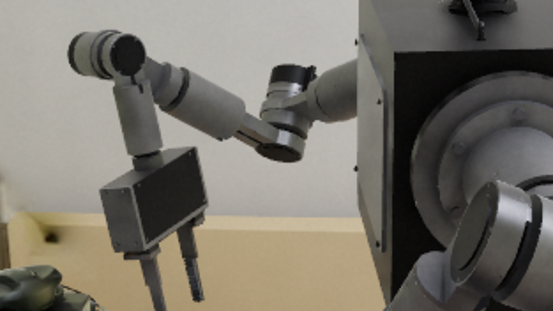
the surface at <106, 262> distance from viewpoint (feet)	8.5
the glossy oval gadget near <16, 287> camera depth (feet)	6.3
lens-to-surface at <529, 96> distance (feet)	3.9
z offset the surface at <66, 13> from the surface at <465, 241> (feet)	4.9
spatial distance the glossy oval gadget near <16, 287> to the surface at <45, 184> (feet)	2.3
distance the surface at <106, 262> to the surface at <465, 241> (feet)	5.3
